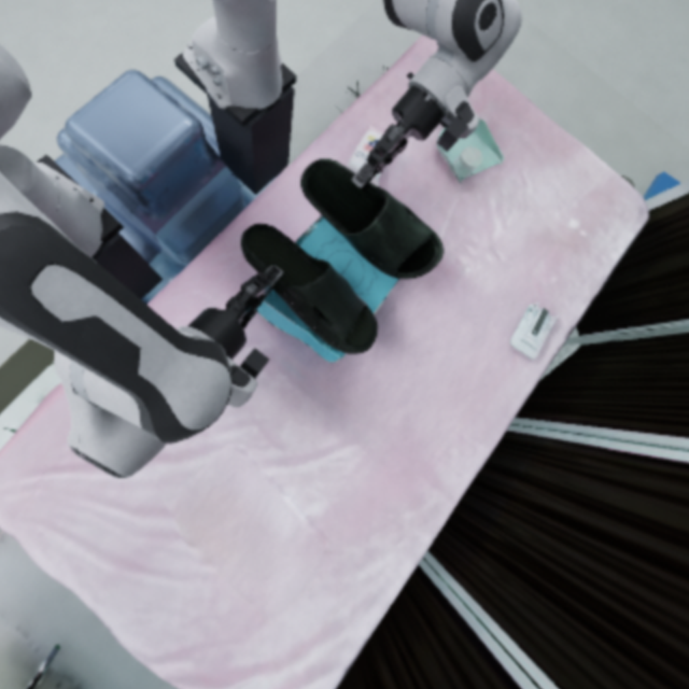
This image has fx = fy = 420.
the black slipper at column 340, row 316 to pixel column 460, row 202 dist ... 0.48 metres
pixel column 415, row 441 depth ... 0.85 metres
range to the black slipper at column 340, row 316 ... 0.65 metres
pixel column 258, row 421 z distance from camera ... 0.81 metres
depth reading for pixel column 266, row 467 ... 0.80 metres
